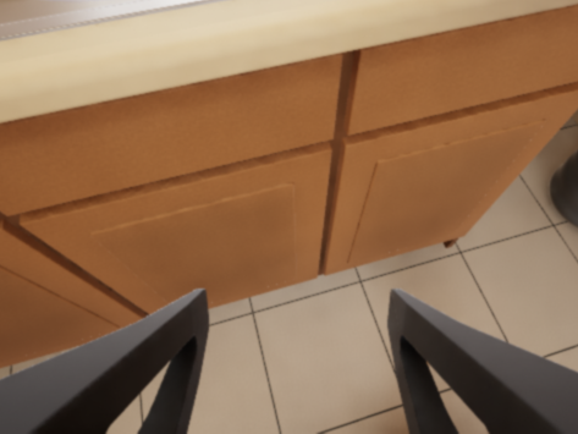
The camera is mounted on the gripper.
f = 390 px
(1) Relative to my fingertips, how far to the side is point <185, 130>? Round it. Tell me briefly.
Solution: From here, 0.12 m to the left.
(2) Determine if the end effector, advanced 0.4 m along its pointing direction, would still be short of point <155, 51>. Return a boolean.
Solution: False
(3) how far point <497, 14> from gripper fingers
Round it. Tell me briefly.
Solution: approx 0.37 m
(4) Aligning with point <155, 51>. Lateral correction? Vertical correction? Round it. Answer in a sentence.
Solution: It needs 0.11 m to the left and 0.07 m up.
(5) What forward distance along the approach axis separates the fingertips from point <185, 130>? Round it. Answer in a sentence.
Solution: It's 0.31 m.
